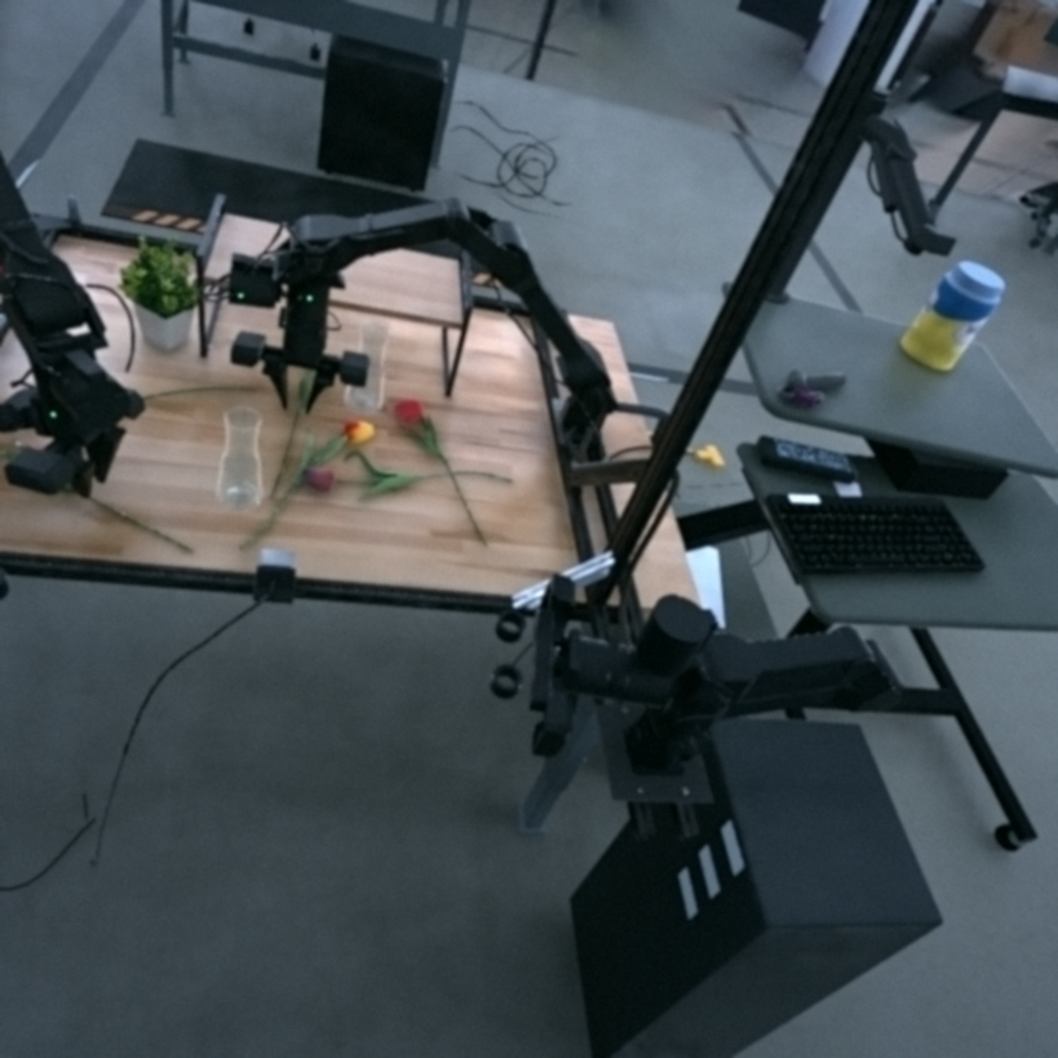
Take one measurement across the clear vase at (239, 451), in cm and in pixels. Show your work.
Real size ~ 14.4 cm
Edge pixels: (239, 406), (239, 512)
Apparent size = 512 - 406 = 106 px
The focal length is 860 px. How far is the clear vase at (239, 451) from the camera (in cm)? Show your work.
Depth = focal length * real size / apparent size = 860 * 14.4 / 106 = 116.8 cm
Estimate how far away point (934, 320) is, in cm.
161.7
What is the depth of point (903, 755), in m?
2.243
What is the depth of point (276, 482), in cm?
119.3
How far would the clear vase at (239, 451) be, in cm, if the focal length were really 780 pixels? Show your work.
Depth = focal length * real size / apparent size = 780 * 14.4 / 106 = 106.0 cm
